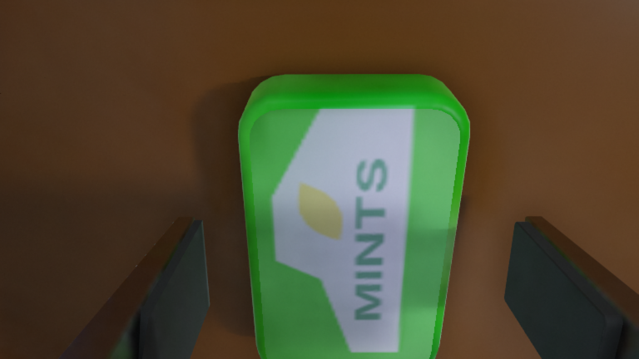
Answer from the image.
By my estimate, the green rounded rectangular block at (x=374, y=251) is 4.8 inches from the camera.
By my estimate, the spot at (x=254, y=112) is 4.2 inches from the camera.
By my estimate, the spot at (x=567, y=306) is 3.8 inches from the camera.
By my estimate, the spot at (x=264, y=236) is 4.7 inches from the camera.
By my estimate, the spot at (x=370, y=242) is 4.8 inches from the camera.
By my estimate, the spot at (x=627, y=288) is 3.5 inches from the camera.
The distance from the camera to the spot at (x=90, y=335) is 3.0 inches.
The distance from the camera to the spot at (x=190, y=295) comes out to 4.2 inches.
